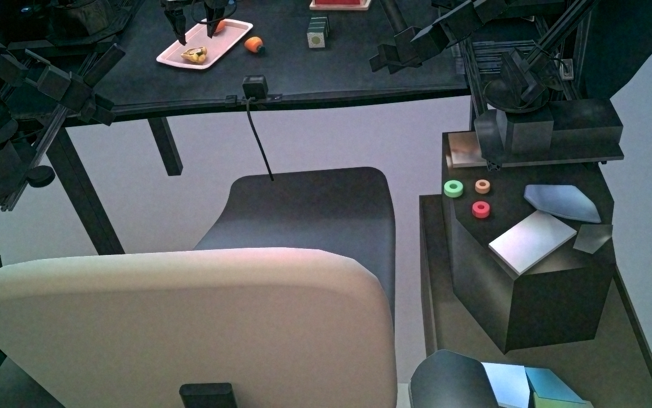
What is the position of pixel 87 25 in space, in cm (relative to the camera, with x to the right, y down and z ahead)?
(-56.4, -42.3, 150.7)

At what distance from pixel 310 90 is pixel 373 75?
13.6 centimetres

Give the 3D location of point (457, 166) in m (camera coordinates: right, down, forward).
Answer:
(0.277, -0.080, 1.337)

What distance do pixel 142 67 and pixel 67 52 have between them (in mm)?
203

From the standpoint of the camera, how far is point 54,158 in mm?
1563

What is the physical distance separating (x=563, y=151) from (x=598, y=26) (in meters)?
0.257

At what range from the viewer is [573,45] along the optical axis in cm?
119.5

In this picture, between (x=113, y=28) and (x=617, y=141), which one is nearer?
(x=617, y=141)

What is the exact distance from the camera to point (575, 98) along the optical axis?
1.178 meters

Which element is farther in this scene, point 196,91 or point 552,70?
point 196,91

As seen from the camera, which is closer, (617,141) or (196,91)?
(617,141)

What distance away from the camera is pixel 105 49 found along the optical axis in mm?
1511

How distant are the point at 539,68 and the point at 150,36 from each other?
98.9 centimetres

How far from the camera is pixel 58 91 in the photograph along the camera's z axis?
100.6 centimetres

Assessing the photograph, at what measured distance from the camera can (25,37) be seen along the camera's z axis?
1555 mm

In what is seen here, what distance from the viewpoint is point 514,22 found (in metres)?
1.435

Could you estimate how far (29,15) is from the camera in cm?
154.0
